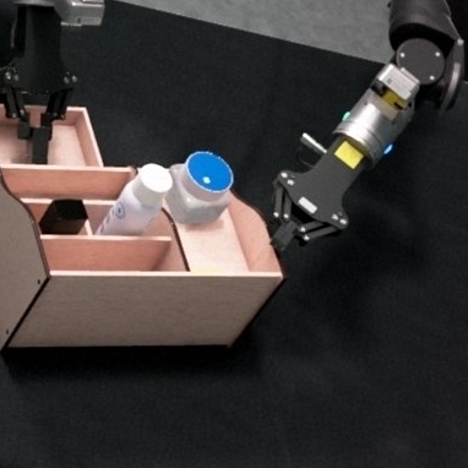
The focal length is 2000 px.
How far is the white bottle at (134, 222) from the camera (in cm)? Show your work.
Actual size ≈ 4.3 cm
Edge pixels: (112, 208), (147, 230)
Apparent size = √((147 - 112)² + (230 - 208)²) = 41 px
Distance from the camera = focal length × actual size / apparent size = 2000 × 4.3 / 41 = 209.8 cm
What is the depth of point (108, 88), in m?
2.38
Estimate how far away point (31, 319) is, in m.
2.05
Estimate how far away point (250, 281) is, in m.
2.10
